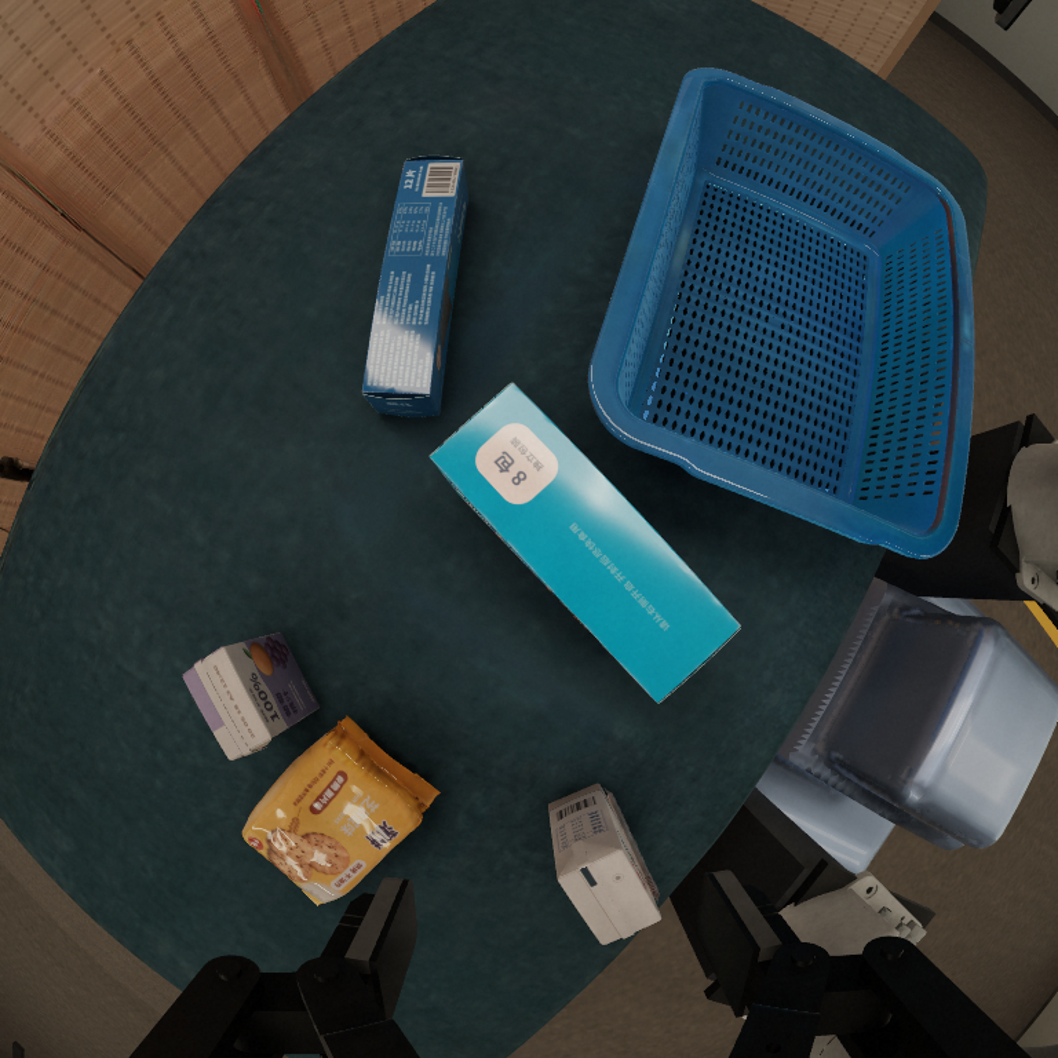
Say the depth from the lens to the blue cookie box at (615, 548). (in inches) The blue cookie box at (615, 548) sits about 9.6in away.
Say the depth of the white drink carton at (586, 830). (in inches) The white drink carton at (586, 830) sits about 11.7in away.
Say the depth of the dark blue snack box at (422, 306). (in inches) The dark blue snack box at (422, 306) sits about 13.4in away.
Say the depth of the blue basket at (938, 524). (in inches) The blue basket at (938, 524) sits about 11.1in away.
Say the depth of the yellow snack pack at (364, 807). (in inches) The yellow snack pack at (364, 807) sits about 12.5in away.
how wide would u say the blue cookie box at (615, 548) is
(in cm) Looks like 5.4cm.
